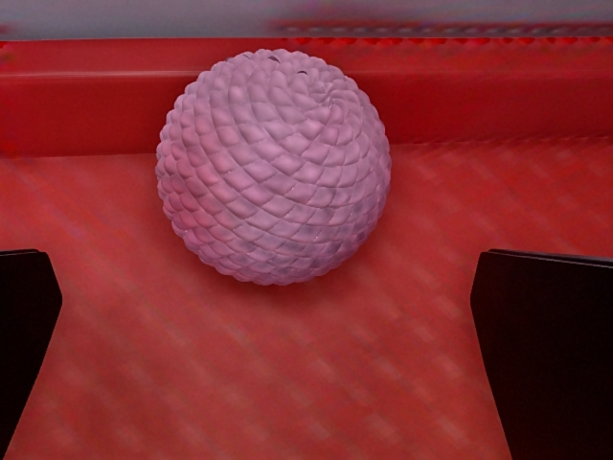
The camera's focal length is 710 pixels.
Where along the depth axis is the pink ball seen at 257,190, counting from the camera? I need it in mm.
around 105 mm
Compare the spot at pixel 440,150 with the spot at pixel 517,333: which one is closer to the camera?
the spot at pixel 517,333
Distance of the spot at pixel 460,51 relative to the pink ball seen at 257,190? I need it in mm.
around 56 mm
